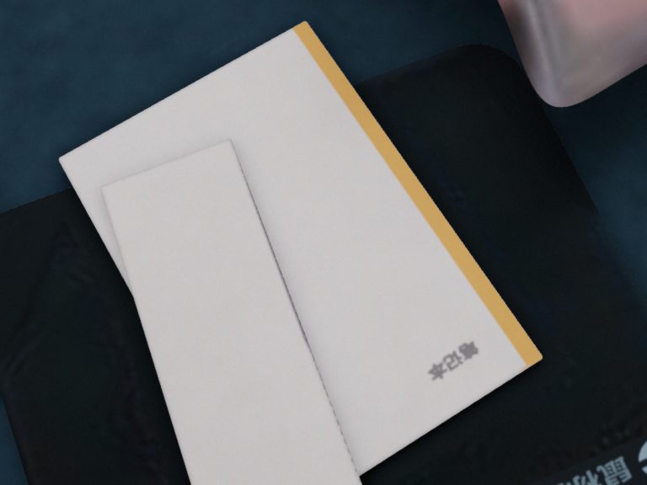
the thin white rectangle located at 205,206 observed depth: 37.2 centimetres
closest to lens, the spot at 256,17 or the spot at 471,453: The spot at 471,453
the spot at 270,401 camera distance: 34.5 centimetres
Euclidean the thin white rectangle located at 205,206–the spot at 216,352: 7.2 centimetres
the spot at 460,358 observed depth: 35.3 centimetres
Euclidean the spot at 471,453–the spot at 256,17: 25.3 centimetres
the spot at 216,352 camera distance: 35.2 centimetres
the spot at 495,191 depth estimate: 38.4 centimetres
